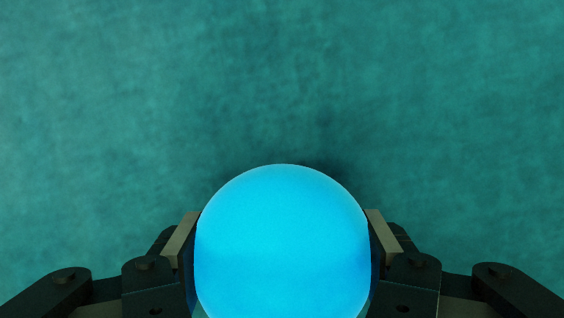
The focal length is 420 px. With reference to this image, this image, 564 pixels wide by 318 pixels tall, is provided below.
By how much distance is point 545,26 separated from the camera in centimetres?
15.5

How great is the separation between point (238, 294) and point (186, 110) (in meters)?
0.08

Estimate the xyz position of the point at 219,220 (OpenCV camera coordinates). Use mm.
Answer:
(-18, 18, 123)

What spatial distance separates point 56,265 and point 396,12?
0.569 ft

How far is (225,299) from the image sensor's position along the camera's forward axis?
0.12 m

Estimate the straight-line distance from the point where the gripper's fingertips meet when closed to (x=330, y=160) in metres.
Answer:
0.04

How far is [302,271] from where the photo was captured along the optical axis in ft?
0.37

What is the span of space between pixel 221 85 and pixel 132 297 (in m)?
0.10

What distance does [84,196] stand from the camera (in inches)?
6.80

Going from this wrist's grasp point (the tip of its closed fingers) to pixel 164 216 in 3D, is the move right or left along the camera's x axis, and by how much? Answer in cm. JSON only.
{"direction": "left", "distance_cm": 4.9}

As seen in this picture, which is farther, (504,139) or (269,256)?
(504,139)

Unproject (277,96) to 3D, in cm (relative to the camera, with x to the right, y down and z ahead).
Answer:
(-0.2, -2.4, 16.2)

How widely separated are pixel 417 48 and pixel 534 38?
0.143 feet

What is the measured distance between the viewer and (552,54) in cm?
15.8

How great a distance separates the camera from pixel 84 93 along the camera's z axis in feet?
0.53

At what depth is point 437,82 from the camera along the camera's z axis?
0.526 feet

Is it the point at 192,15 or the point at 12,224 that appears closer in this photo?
the point at 192,15

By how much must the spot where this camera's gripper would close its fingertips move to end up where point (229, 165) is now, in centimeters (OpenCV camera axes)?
(-2.1, -2.6, 1.8)

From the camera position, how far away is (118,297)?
10.3 centimetres

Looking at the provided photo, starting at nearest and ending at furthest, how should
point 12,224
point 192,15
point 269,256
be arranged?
point 269,256 < point 192,15 < point 12,224

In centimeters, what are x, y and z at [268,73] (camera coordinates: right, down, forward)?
(-0.5, -3.2, 16.0)

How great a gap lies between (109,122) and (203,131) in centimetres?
3.7

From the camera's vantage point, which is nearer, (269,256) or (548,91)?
(269,256)

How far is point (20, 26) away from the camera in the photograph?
157 mm

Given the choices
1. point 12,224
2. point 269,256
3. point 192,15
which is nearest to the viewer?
point 269,256

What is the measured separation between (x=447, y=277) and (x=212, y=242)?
0.213 ft

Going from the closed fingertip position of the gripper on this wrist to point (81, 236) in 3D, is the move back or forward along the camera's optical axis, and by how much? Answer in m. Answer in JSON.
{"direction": "forward", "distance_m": 0.026}
